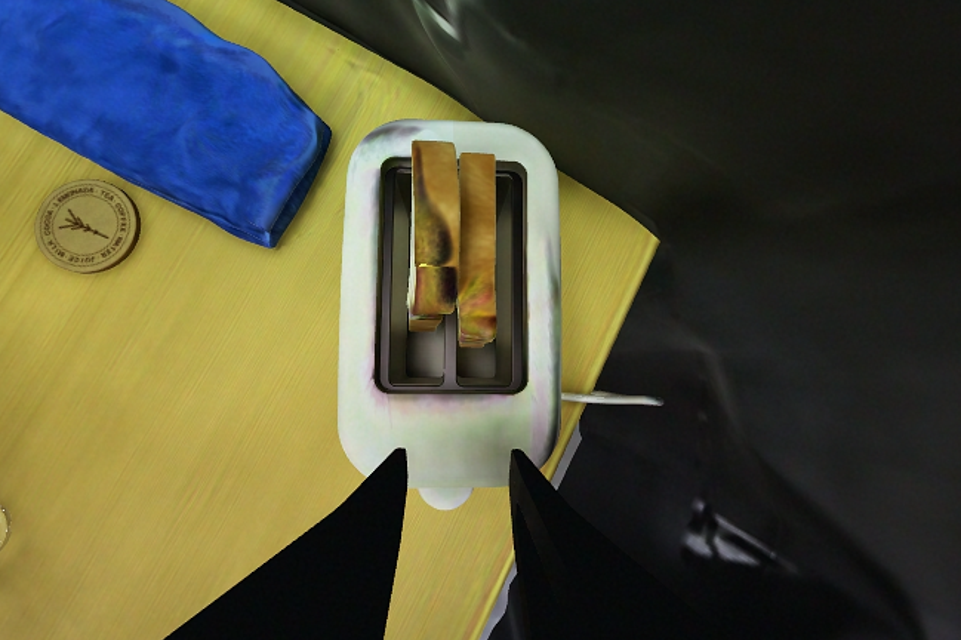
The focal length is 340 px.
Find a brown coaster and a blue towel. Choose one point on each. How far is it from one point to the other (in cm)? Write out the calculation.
Brown coaster: pixel (71, 221), depth ≈ 33.8 cm
Blue towel: pixel (176, 138), depth ≈ 32.2 cm
Offset across the image ≈ 13.9 cm
Depth offset = 33.8 − 32.2 = 1.6 cm
Straight-line distance = √(offset across the image² + depth offset²) = √(13.9² + 1.6²) = 14.0 cm
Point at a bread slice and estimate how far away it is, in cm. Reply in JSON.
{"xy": [436, 298], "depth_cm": 15.9}
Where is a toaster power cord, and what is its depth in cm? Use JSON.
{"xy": [569, 397], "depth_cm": 34.8}
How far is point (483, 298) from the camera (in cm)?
16.5
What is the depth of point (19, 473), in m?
0.324
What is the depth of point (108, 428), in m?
0.331
